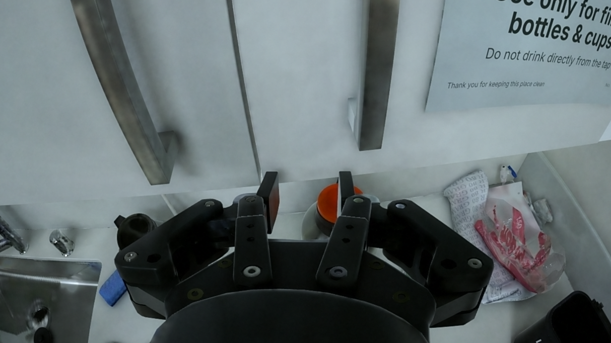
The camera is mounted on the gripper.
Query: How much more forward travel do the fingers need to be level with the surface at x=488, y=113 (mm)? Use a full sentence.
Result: The surface at x=488, y=113 lies ahead of the gripper tips, along the gripper axis, by 21mm.
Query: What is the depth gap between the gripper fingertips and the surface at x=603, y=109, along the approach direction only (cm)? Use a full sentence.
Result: Moving straight along its axis, the tool tip reaches the level of the surface at x=603, y=109 after 4cm.
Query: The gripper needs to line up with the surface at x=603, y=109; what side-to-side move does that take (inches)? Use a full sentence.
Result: The horizontal offset in the image from the tool tip to the surface at x=603, y=109 is 11in to the right.
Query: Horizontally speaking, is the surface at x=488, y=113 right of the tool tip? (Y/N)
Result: Y
